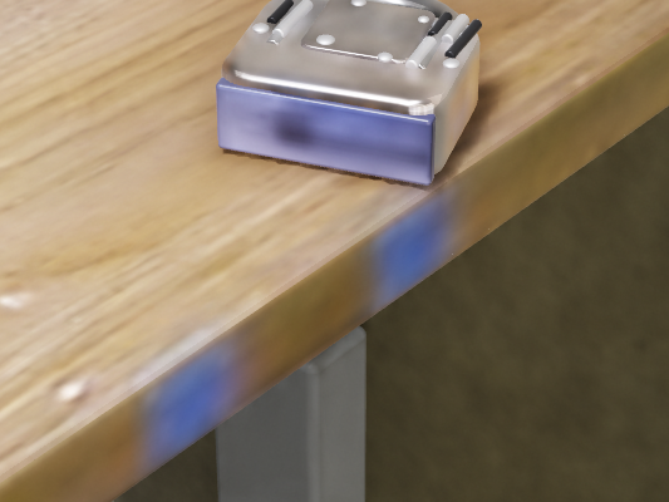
Measured point to point, the surface at column 572, row 42 and the surface at column 319, row 235 are 10.2 centimetres apart.
Measured from the camera, the surface at column 488, row 466 is 122.5 centimetres away.
The camera is separated from the surface at column 441, row 92 by 47.7 centimetres.
